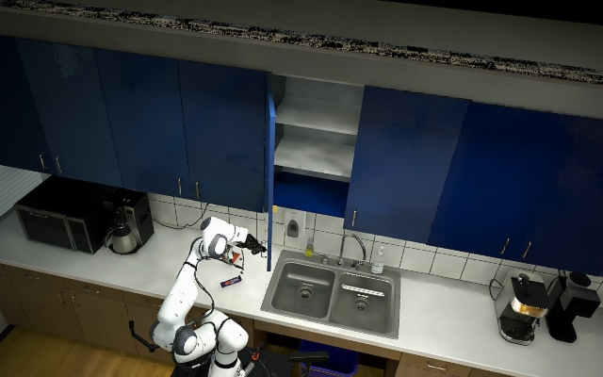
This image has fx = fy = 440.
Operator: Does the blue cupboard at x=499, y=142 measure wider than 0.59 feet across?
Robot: Yes.
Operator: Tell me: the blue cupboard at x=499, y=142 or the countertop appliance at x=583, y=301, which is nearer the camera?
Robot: blue cupboard
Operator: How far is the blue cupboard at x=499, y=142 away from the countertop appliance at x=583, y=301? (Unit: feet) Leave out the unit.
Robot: 3.8
